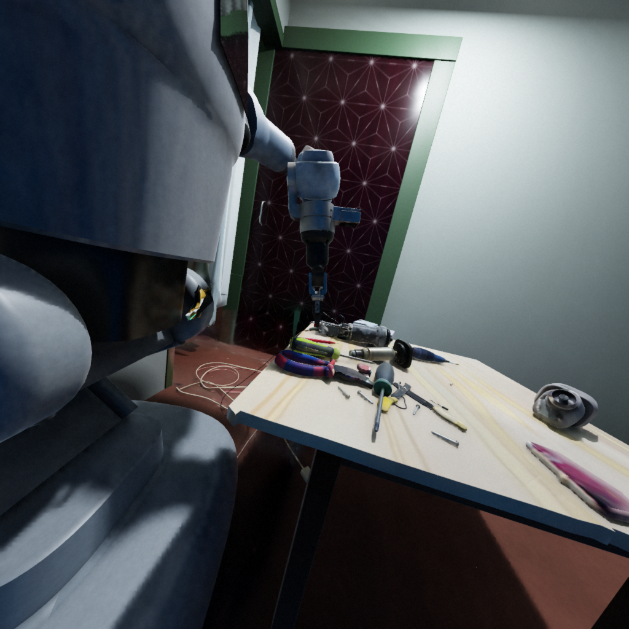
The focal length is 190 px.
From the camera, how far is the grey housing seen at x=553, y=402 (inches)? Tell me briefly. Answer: Close to 14.0 inches.
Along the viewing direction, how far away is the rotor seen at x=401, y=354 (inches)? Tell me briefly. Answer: 19.3 inches from the camera.
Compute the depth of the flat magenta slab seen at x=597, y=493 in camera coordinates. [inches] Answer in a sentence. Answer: That's 8.4 inches.
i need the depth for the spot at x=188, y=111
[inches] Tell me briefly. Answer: Approximately 6.3 inches.
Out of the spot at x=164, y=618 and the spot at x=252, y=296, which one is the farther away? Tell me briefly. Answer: The spot at x=252, y=296.
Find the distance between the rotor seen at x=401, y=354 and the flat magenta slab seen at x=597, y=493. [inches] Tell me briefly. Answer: 12.1 inches
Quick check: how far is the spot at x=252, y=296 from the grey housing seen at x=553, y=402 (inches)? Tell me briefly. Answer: ~59.8 inches
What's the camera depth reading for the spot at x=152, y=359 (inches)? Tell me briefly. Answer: Roughly 32.8 inches.
